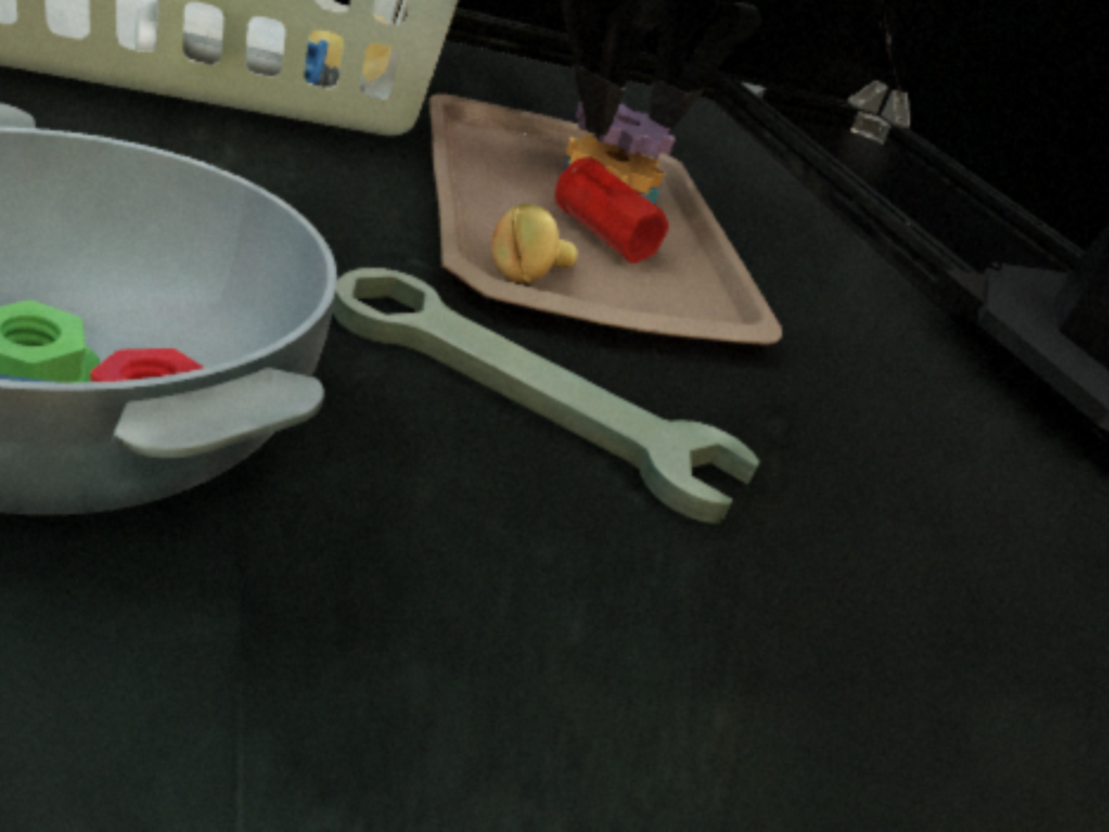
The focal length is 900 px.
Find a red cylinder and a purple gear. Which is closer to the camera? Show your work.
Red cylinder: at (605, 212), depth ≈ 42.0 cm
Purple gear: at (645, 131), depth ≈ 47.2 cm
Comparison: 42.0 < 47.2
Closer: red cylinder
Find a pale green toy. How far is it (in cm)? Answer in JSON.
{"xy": [624, 430], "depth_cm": 30.3}
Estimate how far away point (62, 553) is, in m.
0.207
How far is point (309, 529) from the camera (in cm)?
23.7
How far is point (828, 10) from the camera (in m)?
0.774
